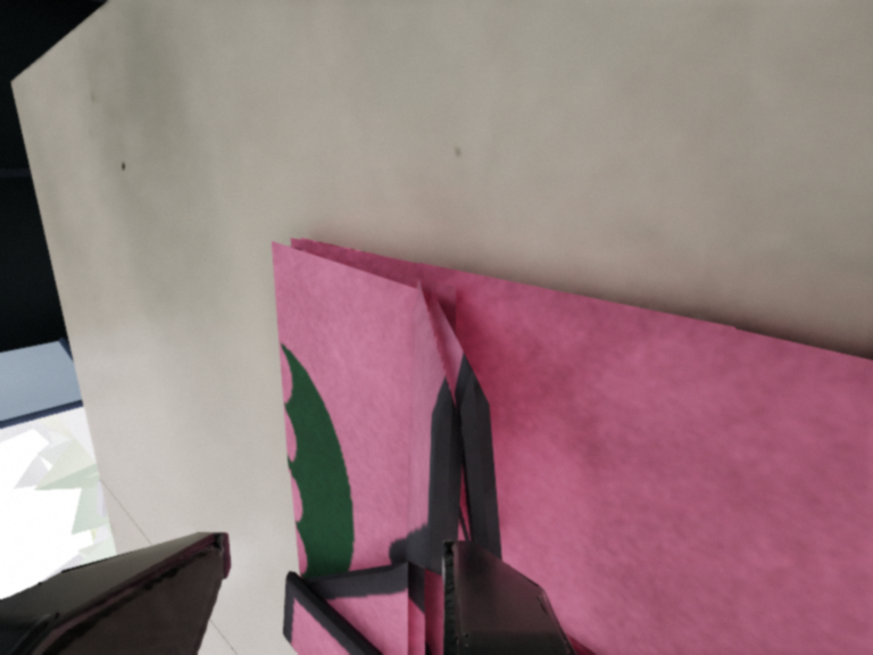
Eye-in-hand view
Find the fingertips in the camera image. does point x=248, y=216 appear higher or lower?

In the camera image, point x=248, y=216 appears higher than the fingertips.

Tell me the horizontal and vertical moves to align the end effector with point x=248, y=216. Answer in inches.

2.6 inches to the left and 1.2 inches up should do it.

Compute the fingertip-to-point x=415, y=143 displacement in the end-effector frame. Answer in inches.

Shift 0.3 inches to the right, 2.1 inches up and 4.0 inches forward.

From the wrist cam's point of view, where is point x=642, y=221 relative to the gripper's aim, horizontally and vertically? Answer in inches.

Shift it 2.1 inches to the right and 1.4 inches up.

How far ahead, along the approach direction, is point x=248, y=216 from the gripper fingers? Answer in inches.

Roughly 7.1 inches.

